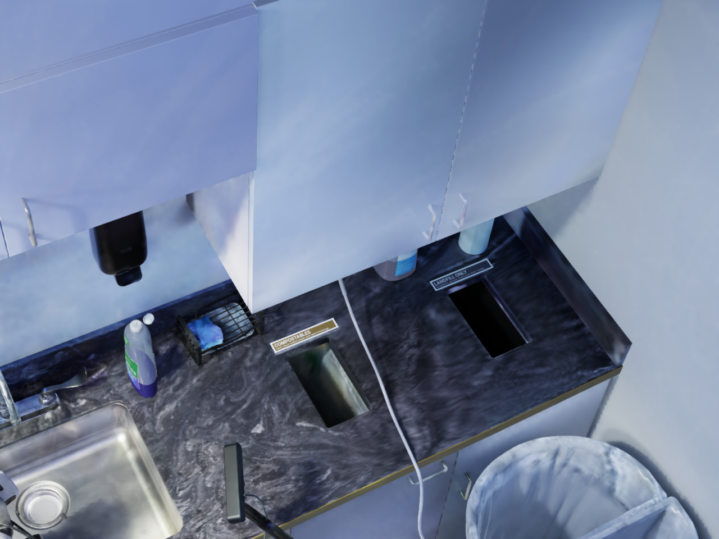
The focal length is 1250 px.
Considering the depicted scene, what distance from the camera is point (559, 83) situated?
2.589m

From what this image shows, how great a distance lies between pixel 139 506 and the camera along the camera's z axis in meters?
3.044

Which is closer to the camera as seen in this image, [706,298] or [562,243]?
[706,298]

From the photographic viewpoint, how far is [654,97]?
8.840 ft

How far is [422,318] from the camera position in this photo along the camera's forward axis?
325.9 centimetres

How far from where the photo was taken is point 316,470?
297.5cm

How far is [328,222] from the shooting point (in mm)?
2555

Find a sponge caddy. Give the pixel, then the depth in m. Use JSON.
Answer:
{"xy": [198, 361], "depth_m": 3.094}

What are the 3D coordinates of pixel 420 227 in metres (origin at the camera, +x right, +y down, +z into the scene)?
(0.135, -0.092, 2.756)

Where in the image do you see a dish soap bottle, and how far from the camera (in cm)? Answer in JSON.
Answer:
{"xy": [137, 361], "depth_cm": 292.6}

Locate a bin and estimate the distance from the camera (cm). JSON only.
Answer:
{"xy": [551, 505], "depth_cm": 340.5}

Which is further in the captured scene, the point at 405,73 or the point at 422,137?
the point at 422,137

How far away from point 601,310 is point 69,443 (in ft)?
4.519

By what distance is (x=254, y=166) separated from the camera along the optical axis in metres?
2.271

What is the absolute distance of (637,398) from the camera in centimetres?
321.0

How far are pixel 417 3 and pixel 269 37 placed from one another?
0.289m

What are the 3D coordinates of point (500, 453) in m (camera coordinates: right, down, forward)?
(0.369, 0.482, 3.275)

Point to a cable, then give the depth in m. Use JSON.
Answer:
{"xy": [384, 392], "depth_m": 3.087}

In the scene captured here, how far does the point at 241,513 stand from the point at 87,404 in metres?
0.630

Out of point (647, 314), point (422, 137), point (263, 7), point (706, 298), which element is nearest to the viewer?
point (263, 7)

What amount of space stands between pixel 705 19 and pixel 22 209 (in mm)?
1356
